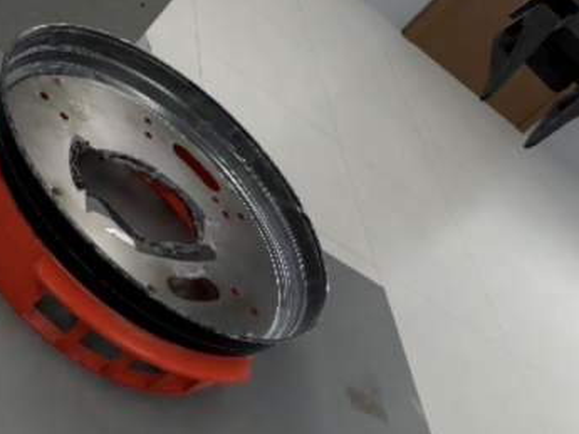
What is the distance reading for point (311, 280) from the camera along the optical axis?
569mm

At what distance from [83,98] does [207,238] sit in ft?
0.40

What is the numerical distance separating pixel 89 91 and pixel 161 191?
3.93 inches

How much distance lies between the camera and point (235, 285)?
0.54 meters

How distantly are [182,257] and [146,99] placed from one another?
146 millimetres

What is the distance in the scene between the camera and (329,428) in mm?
593

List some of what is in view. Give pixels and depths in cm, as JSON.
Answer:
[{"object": "round base plate", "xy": [217, 168], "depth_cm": 62.5}]

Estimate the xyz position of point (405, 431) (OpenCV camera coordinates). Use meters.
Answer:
(0.086, 0.162, 0.665)

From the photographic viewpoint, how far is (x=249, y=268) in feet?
1.85

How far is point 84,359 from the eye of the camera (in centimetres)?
45.9

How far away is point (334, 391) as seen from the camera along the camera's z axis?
63.0 cm

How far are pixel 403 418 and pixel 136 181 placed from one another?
0.27 meters

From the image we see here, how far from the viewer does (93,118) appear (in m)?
0.55

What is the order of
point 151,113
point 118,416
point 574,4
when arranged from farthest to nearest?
point 574,4 → point 151,113 → point 118,416

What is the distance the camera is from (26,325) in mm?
447

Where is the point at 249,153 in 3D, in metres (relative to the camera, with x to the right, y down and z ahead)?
(-0.029, -0.045, 0.625)

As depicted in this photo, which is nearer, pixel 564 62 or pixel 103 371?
pixel 103 371

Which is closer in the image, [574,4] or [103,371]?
[103,371]
